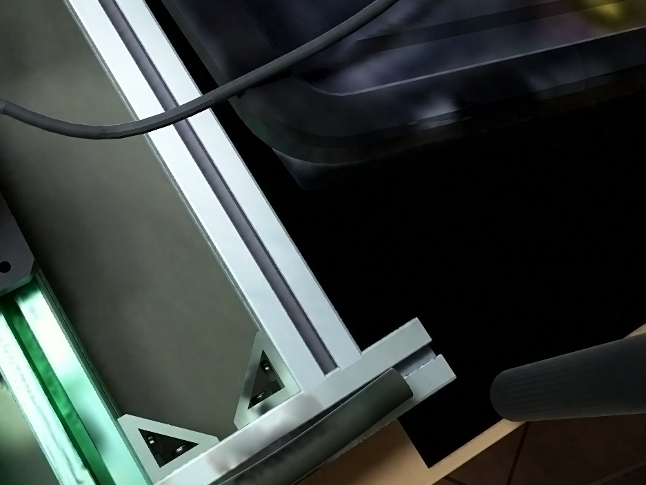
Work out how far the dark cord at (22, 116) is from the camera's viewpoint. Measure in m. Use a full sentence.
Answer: The dark cord at (22, 116) appears at a camera distance of 0.303 m.
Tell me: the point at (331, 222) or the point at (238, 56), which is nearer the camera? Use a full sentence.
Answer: Of the two, the point at (331, 222) and the point at (238, 56), the one nearest the camera is the point at (238, 56).
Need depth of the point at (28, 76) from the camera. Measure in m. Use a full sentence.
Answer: From the viewpoint of this photo, the point at (28, 76) is 0.502 m away.
